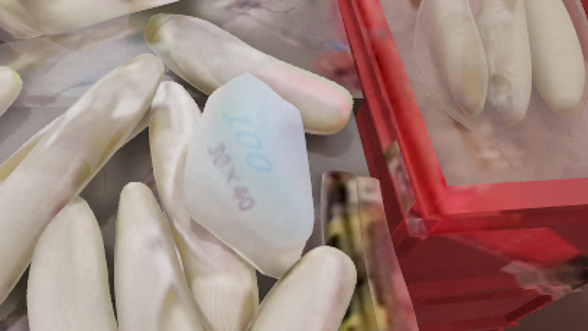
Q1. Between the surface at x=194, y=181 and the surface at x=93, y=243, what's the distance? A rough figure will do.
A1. Approx. 11cm.

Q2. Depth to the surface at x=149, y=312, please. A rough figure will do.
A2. Approx. 42cm.

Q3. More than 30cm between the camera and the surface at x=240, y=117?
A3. Yes.

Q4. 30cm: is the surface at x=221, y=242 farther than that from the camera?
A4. Yes.

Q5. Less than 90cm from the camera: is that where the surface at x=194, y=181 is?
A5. Yes.

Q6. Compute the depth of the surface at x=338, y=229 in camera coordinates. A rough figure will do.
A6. Approx. 54cm.

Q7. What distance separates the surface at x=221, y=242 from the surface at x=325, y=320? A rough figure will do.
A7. Approx. 11cm.

